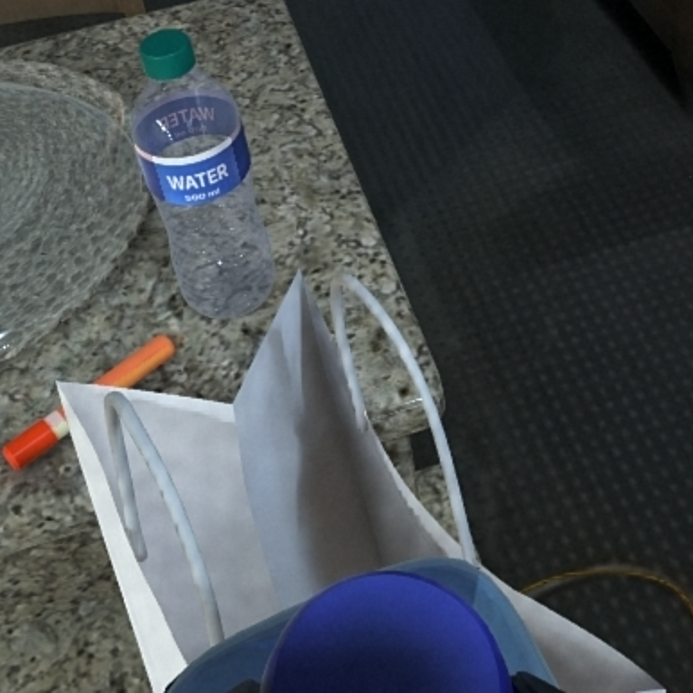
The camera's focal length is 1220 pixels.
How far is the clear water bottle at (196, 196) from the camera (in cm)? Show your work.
True size ≈ 5.9 cm
Opposite edges: (158, 206), (252, 182)
Apparent size = sqrt((252 - 158)^2 + (206 - 182)^2) = 97 px
Depth = focal length * true size / apparent size = 1220 * 5.9 / 97 = 74.2 cm
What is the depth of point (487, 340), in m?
2.03
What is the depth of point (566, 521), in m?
1.76
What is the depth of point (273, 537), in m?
0.56
